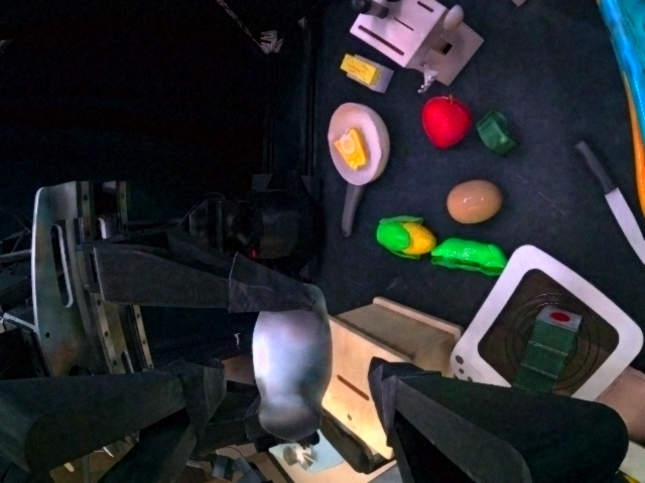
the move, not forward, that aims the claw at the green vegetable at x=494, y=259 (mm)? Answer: Move the gripper 177 millimetres to the right and 1 millimetre up.
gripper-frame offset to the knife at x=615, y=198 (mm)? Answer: The TCP reaches the knife at x=615, y=198 after a tool-frame translation of 259 millimetres to the right, 69 millimetres up and 83 millimetres forward.
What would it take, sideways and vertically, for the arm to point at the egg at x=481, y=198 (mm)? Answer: The move is 159 millimetres to the right and 59 millimetres up.
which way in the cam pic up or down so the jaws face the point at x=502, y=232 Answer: It's up.
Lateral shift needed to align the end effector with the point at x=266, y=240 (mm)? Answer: About 86 millimetres to the left.
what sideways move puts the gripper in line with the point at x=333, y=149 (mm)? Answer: For the point at x=333, y=149: 26 millimetres to the right.
